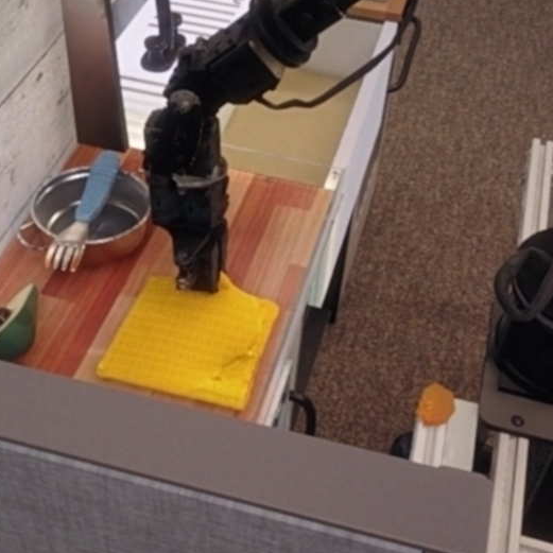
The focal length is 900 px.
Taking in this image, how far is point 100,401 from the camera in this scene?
0.326 meters

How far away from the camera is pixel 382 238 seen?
154.6cm

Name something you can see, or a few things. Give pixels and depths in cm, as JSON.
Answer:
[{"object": "blue handled fork", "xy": [86, 212], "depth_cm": 71.0}, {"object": "avocado", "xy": [11, 324], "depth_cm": 61.3}, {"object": "yellow cloth", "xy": [214, 345], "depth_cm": 66.0}]

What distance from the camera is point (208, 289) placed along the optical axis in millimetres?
673

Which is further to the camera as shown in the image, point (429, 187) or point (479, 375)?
point (429, 187)

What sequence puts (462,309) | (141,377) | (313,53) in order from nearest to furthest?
1. (141,377)
2. (313,53)
3. (462,309)

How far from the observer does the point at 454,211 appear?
1.607m

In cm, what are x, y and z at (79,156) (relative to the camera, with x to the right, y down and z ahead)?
(-18.1, -11.0, 81.8)

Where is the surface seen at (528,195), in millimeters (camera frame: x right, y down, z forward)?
(222, -72, 813)

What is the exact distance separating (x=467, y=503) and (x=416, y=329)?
110.7 centimetres

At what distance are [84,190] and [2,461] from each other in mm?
469

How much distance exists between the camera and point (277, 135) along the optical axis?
1.018m

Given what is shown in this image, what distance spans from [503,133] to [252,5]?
4.458 feet

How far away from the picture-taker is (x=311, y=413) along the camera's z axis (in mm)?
954

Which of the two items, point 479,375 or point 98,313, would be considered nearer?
point 98,313

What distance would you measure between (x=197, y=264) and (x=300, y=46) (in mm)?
189

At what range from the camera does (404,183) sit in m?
1.655

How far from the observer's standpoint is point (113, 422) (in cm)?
32.0
